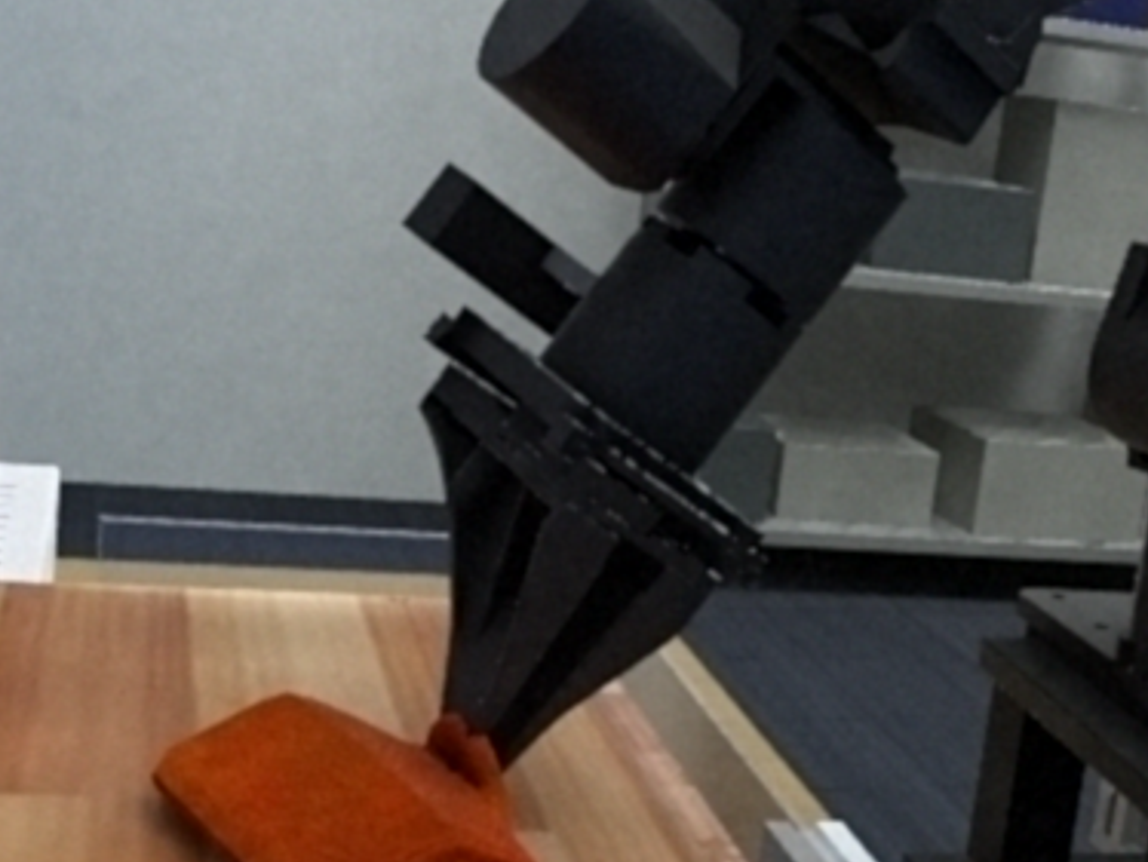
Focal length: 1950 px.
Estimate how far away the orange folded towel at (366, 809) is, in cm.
50.2
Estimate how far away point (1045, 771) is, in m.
0.744
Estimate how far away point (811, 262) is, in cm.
54.6
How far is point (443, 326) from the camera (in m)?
0.571
